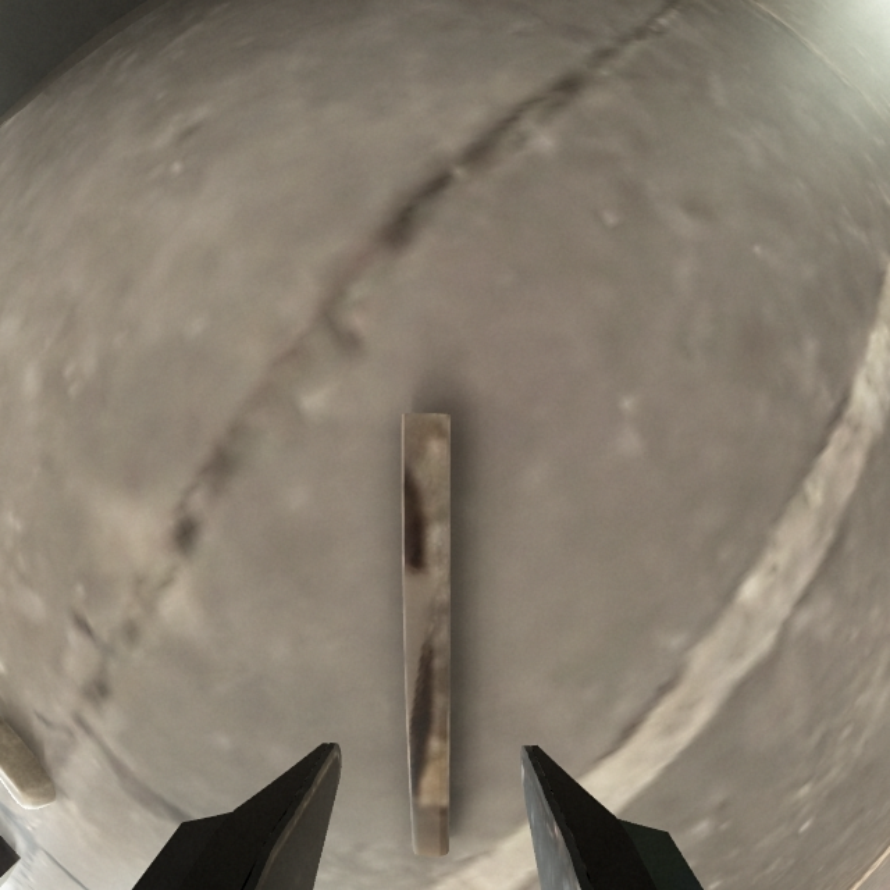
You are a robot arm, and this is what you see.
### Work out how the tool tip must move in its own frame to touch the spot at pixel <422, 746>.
0.3 centimetres left, 1.8 centimetres down, 2.9 centimetres forward

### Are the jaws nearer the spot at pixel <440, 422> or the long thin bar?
The long thin bar

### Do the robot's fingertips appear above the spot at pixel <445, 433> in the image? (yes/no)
No

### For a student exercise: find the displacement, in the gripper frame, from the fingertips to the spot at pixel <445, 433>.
0.3 centimetres right, 6.1 centimetres up, 2.9 centimetres forward

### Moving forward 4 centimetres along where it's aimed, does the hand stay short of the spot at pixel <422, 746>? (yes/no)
No

